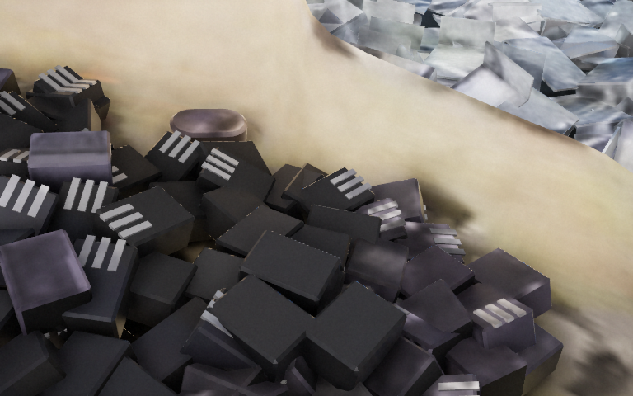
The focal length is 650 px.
Operator: quick q: point (601, 285) farther from cam than point (2, 189)? True or false?
Robot: True
Operator: quick q: point (274, 264) farther from cam than point (16, 139)? True or false?
Robot: False
Operator: quick q: point (321, 52) farther from cam than point (129, 234)? True or false?
Robot: True
Operator: Is point (67, 290) less than 7 cm away from where the picture was taken? True or false?
Robot: False
